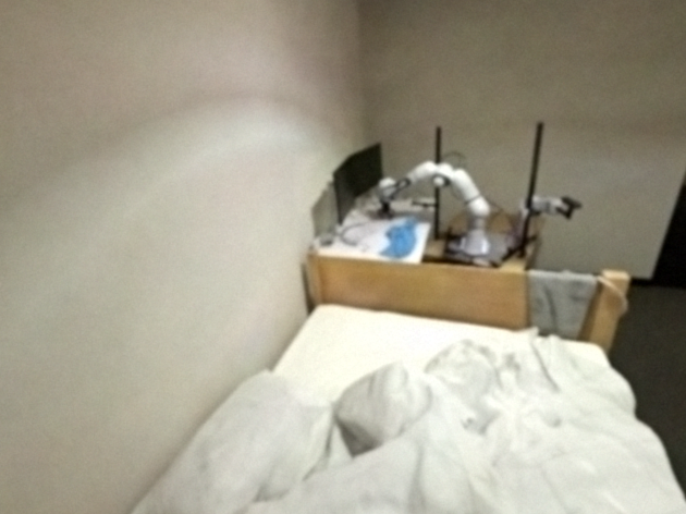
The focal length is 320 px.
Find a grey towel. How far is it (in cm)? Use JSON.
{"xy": [558, 303], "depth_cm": 159.1}
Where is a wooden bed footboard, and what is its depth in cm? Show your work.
Location: (427, 296)
Edges: (310, 280), (529, 302)
Apparent span = sqrt((529 - 310)**2 + (302 - 280)**2) = 220 px
Physical span ~ 124.5 cm
Distance from the camera = focal length * physical span / apparent span = 320 * 124.5 / 220 = 181.1 cm
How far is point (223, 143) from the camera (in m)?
1.428
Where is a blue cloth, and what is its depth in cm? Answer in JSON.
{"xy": [400, 237], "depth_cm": 218.8}
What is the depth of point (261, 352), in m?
1.810
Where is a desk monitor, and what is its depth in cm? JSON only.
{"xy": [344, 184], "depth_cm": 228.7}
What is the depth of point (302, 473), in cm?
115.9
